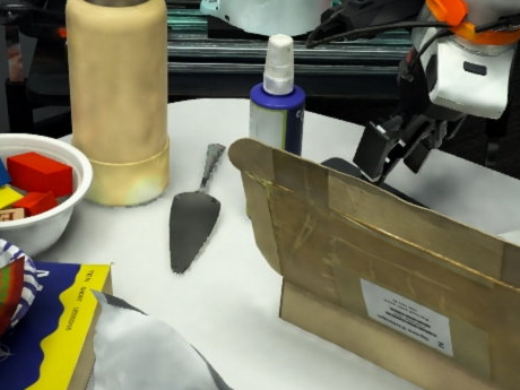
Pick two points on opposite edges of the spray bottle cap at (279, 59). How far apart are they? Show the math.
Actual size ≈ 4.1 cm
Opposite edges: (279, 34), (279, 79)
Apparent size = 79 - 34 = 45 px
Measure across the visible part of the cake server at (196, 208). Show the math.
Actual size ≈ 4.7 cm
Opposite edges: (171, 202), (219, 214)
Apparent size = √((219 - 171)² + (214 - 202)²) = 49 px
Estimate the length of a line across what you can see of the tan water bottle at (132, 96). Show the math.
Actual size ≈ 8.9 cm
Opposite edges: (70, 98), (167, 96)
Apparent size = √((167 - 70)² + (98 - 96)²) = 97 px
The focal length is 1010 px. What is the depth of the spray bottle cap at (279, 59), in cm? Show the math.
Distance = focal length × actual size / apparent size = 1010 × 4.1 / 45 = 92.0 cm
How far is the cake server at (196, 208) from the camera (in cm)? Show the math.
Distance = focal length × actual size / apparent size = 1010 × 4.7 / 49 = 96.9 cm
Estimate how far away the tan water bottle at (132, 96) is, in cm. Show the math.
Distance = focal length × actual size / apparent size = 1010 × 8.9 / 97 = 92.7 cm
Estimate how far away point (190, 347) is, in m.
0.506
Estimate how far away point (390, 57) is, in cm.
127.4
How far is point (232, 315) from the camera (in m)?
0.873
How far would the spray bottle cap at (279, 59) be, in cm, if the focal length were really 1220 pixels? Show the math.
Distance = focal length × actual size / apparent size = 1220 × 4.1 / 45 = 111.2 cm
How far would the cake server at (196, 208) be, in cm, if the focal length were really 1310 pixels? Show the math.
Distance = focal length × actual size / apparent size = 1310 × 4.7 / 49 = 125.7 cm
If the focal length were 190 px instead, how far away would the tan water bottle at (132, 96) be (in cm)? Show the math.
Distance = focal length × actual size / apparent size = 190 × 8.9 / 97 = 17.4 cm
